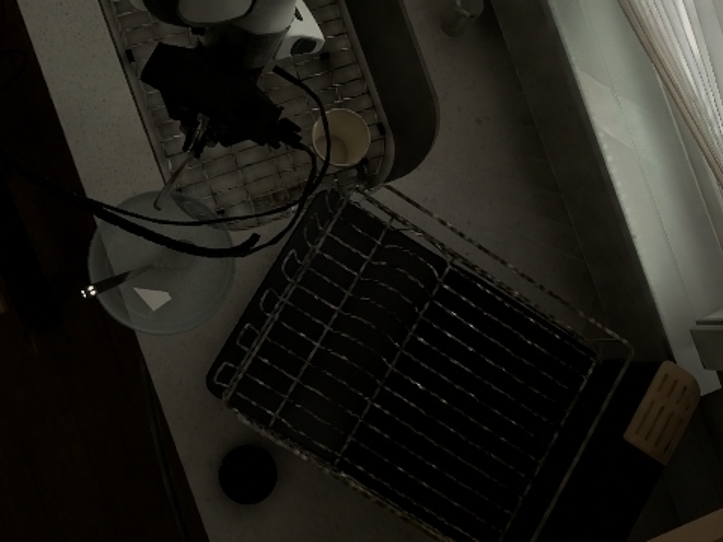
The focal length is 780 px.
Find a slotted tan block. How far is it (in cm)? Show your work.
Position in the image: (675, 386)
Opposite edges: (643, 452), (686, 370)
Apparent span = √((686 − 643)² + (452 − 370)²) = 93 px
Actual span ≈ 11.0 cm
Depth = focal length × actual span / apparent span = 780 × 11.0 / 93 = 92.3 cm
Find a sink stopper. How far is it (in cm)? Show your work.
Position in the image: (246, 470)
Opposite edges: (247, 444), (247, 504)
Apparent span = 504 − 444 = 60 px
Actual span ≈ 7.4 cm
Depth = focal length × actual span / apparent span = 780 × 7.4 / 60 = 96.2 cm
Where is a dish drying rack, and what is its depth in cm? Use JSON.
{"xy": [440, 380], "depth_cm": 98.6}
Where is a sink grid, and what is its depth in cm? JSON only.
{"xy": [323, 56], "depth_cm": 129.6}
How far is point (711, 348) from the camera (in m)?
0.91
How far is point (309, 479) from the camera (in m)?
1.03
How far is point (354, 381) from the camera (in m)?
0.99
